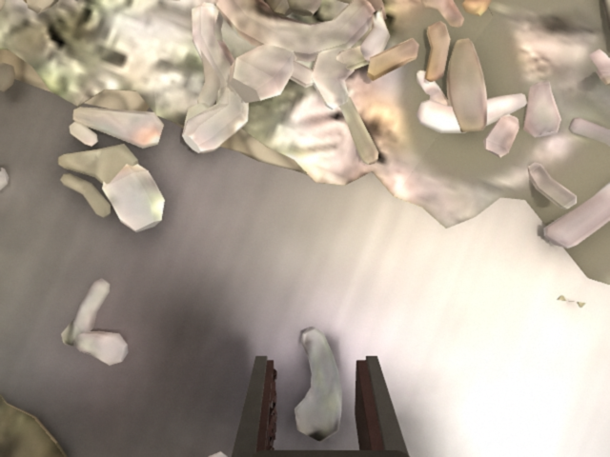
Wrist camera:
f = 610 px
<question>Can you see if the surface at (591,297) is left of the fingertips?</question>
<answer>no</answer>
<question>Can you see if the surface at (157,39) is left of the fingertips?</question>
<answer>yes</answer>
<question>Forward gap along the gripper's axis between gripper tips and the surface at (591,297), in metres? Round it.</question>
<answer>0.04 metres</answer>
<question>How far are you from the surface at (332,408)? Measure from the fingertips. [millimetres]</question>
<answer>29 millimetres</answer>
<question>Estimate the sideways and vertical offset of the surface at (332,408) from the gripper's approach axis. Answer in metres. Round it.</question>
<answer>right 0.01 metres, down 0.02 metres</answer>
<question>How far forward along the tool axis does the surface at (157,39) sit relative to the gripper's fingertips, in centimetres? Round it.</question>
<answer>7 centimetres</answer>
